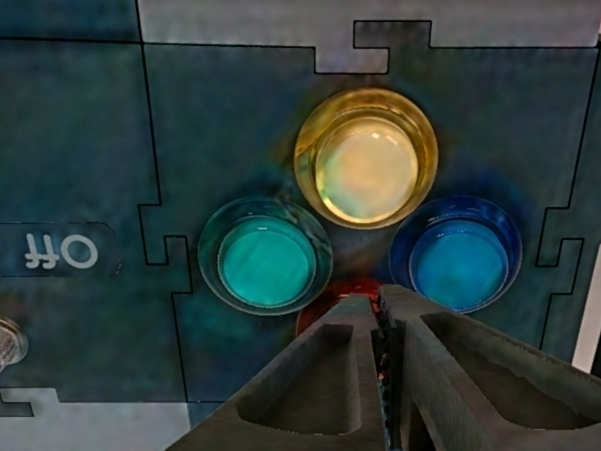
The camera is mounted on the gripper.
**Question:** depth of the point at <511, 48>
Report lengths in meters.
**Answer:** Roughly 0.134m from the viewpoint.

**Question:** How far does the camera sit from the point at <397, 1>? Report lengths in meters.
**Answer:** 0.131m.

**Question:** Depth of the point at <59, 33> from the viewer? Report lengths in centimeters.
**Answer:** The depth is 13.6cm.

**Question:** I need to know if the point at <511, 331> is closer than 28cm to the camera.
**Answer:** yes

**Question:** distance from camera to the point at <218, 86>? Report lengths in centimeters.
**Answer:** 14.0cm.

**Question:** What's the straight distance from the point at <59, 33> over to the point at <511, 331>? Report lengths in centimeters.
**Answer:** 13.3cm

